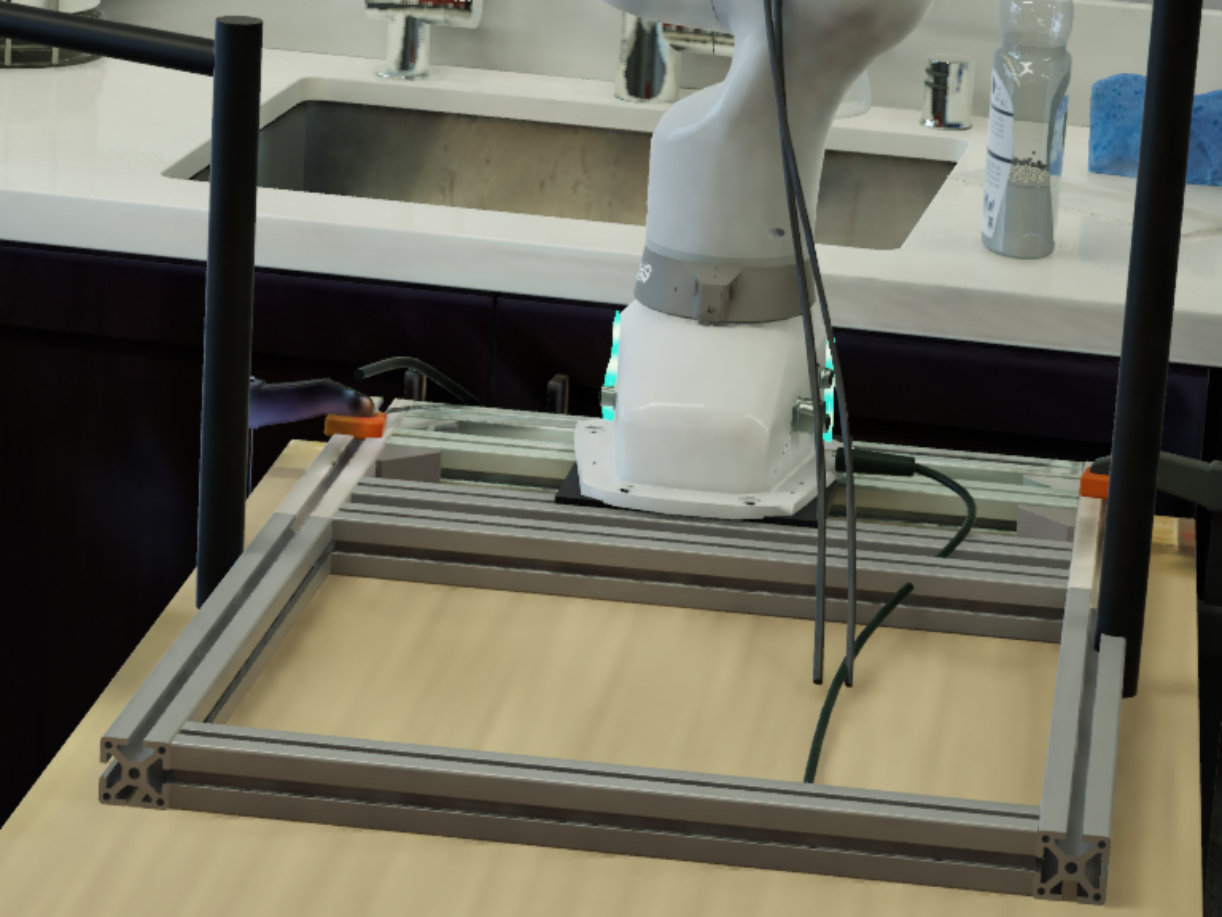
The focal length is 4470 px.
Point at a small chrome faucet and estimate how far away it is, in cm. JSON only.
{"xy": [416, 45], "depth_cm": 371.4}
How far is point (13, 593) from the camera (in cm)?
335.8
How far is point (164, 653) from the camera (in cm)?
260.9
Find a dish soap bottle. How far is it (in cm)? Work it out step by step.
Pixel: (1041, 27)
Edge pixels: (988, 125), (1065, 131)
Apparent size = √((1065 - 988)² + (131 - 125)²) = 77 px
Actual size ≈ 5.7 cm
Distance = focal length × actual size / apparent size = 4470 × 5.7 / 77 = 330.9 cm
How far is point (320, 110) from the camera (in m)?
3.719
